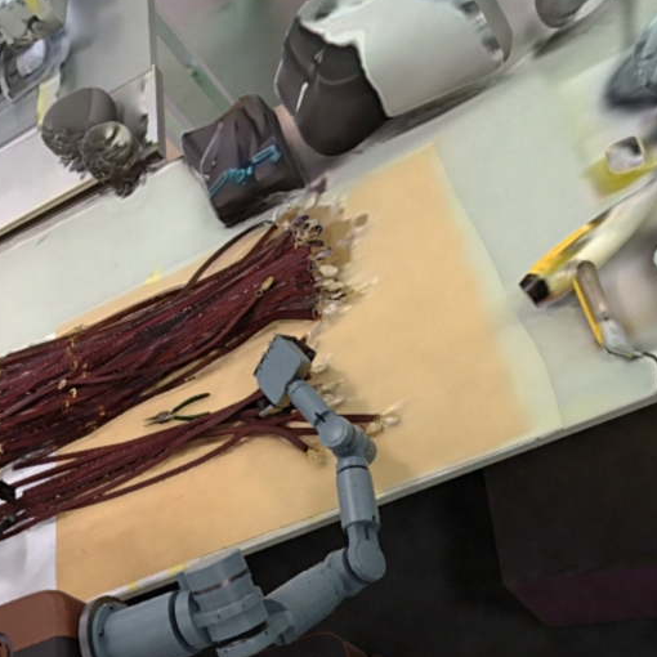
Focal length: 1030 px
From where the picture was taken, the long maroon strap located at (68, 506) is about 7 ft away.
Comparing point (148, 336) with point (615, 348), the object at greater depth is point (148, 336).
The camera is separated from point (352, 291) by 7 ft.
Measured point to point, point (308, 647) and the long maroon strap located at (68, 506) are 2 ft apart.
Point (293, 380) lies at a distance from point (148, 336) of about 2 ft.
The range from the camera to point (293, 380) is 6 ft.
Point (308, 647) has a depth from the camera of 8 ft.
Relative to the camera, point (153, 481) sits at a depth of 7 ft.
